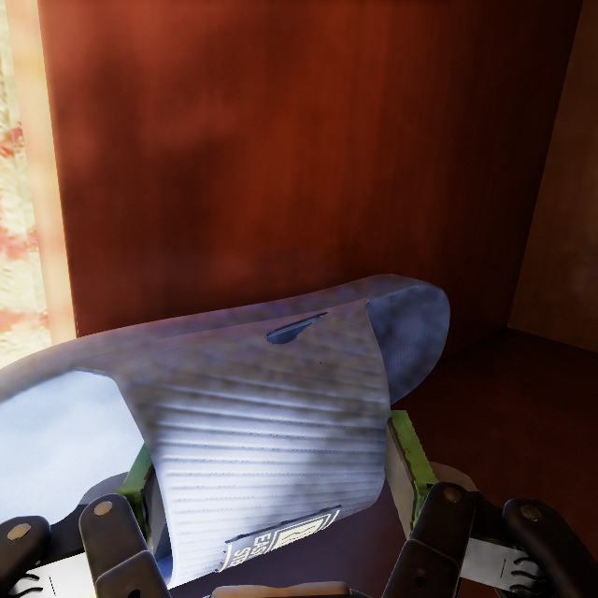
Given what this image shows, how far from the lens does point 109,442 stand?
0.459ft

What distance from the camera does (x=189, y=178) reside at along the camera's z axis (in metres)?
0.184

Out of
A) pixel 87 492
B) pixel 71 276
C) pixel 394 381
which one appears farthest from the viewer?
pixel 394 381

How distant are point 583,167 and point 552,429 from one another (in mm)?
355

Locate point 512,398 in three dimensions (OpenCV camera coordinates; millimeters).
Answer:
(209, 98, 362)

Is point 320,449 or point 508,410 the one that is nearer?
point 320,449

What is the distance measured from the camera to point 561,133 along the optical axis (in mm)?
487

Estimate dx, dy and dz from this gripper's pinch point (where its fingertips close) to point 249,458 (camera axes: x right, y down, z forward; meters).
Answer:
(-0.009, 0.003, -0.033)

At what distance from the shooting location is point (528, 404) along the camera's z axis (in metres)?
0.353

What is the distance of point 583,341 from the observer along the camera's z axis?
500 mm

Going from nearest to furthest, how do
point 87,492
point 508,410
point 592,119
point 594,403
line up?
point 87,492 → point 508,410 → point 594,403 → point 592,119

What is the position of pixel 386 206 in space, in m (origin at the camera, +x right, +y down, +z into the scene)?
(0.070, -0.074, 0.296)

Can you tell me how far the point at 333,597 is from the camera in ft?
0.259

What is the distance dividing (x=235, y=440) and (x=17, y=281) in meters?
0.188

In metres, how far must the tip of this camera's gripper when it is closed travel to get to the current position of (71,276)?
0.110

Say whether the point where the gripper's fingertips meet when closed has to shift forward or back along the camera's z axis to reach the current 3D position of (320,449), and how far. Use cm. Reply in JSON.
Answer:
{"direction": "back", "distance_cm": 2.5}

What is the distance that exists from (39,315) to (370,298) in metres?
0.206

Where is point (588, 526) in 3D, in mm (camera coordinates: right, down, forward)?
(173, 136, 221)

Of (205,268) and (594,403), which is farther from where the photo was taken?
(594,403)

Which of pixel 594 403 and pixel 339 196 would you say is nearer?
pixel 339 196

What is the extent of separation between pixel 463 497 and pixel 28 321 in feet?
0.829

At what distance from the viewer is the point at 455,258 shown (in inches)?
15.69

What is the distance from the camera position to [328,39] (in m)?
0.219

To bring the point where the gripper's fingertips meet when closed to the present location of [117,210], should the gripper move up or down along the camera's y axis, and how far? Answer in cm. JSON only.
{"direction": "up", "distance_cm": 8.9}

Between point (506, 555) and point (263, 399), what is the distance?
0.078 m

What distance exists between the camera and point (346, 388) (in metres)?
0.132

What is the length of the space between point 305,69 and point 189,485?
21.8cm
